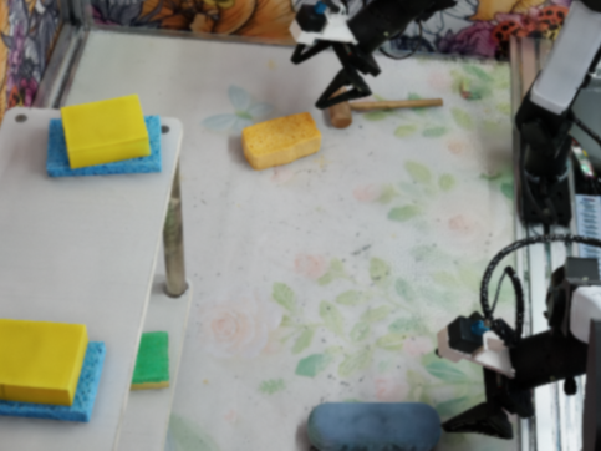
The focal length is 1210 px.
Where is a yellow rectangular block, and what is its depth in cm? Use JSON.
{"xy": [11, 343], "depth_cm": 108.4}
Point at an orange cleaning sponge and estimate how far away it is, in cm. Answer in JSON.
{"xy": [302, 136], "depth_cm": 178.3}
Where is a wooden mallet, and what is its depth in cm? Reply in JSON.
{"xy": [339, 111], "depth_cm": 182.4}
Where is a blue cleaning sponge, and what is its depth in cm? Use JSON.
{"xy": [139, 165], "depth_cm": 128.1}
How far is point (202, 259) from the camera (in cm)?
165.7
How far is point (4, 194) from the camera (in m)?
1.263
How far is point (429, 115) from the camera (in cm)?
187.2
